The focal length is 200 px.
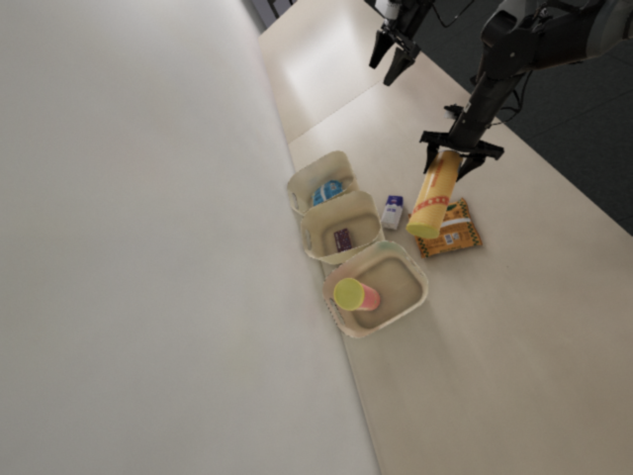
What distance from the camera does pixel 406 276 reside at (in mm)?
589

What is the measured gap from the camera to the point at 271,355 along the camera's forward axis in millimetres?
334

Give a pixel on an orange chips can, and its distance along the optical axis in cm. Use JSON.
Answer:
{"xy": [443, 171], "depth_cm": 45.9}

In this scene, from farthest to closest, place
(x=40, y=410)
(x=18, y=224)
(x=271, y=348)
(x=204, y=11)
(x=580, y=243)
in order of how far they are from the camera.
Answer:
(x=204, y=11) > (x=580, y=243) > (x=271, y=348) > (x=18, y=224) > (x=40, y=410)

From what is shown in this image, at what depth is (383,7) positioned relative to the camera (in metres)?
0.410

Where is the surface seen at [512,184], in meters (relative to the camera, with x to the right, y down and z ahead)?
(0.539, -0.145, 0.545)

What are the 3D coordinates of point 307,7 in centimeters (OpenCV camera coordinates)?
(-6.8, -167.4, 144.4)

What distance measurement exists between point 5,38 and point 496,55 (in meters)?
0.615

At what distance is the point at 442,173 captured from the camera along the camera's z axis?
45.8 centimetres

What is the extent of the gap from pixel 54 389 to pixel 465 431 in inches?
26.77

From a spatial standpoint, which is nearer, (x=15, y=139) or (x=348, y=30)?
(x=15, y=139)

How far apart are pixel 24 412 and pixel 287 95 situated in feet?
4.729

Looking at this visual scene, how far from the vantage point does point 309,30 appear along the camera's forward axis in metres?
1.326

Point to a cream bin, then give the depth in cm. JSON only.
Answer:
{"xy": [337, 162], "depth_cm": 73.5}

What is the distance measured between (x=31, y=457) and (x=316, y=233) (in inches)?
25.72

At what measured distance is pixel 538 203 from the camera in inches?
19.98

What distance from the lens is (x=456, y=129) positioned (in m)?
0.407

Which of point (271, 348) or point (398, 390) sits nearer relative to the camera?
point (271, 348)

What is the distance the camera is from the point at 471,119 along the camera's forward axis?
1.236 feet
